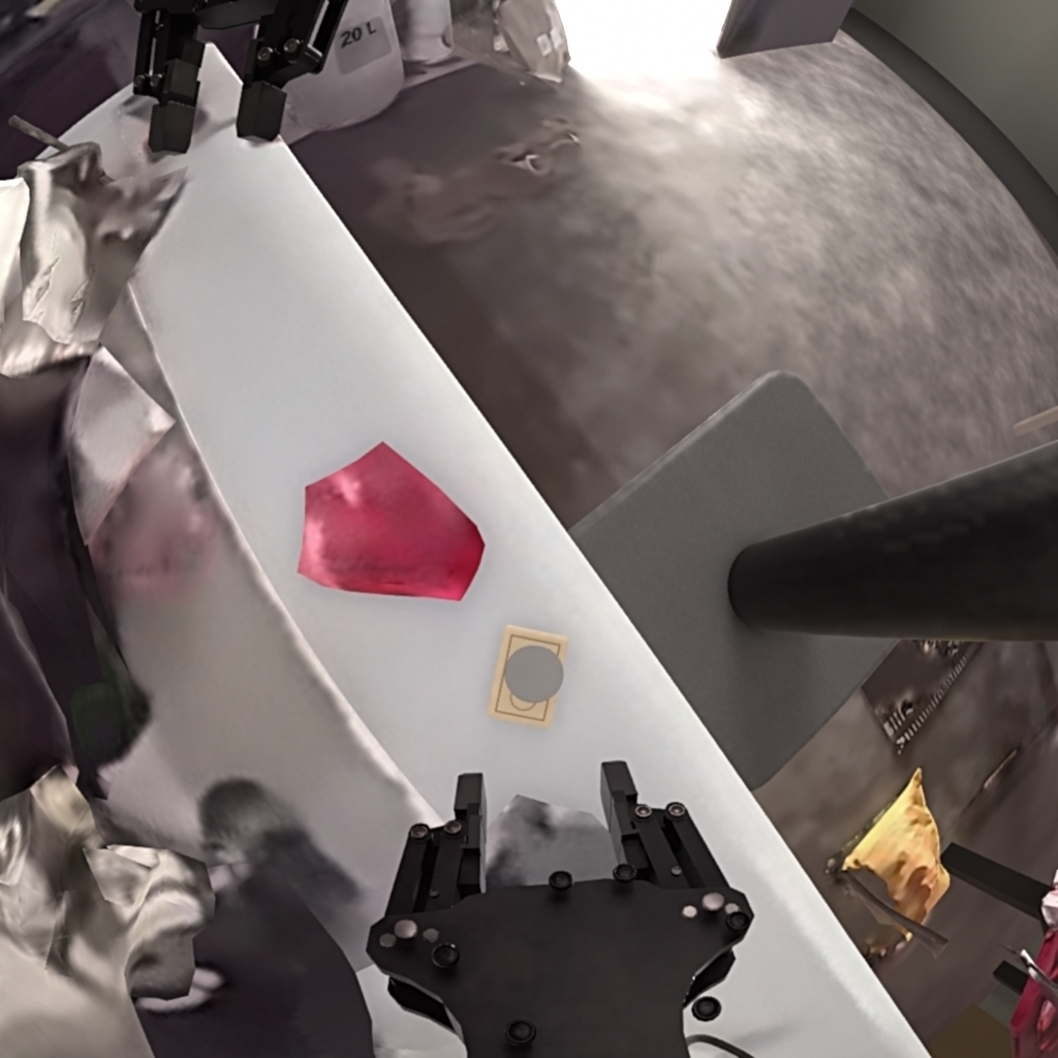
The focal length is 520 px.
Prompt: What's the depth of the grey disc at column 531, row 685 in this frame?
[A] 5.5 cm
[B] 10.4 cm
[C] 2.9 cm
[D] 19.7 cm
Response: D

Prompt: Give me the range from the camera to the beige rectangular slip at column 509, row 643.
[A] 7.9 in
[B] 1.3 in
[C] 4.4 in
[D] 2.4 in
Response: A

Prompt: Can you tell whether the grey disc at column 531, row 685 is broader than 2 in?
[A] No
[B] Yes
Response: A

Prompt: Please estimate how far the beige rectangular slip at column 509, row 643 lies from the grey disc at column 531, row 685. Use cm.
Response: 1.9 cm

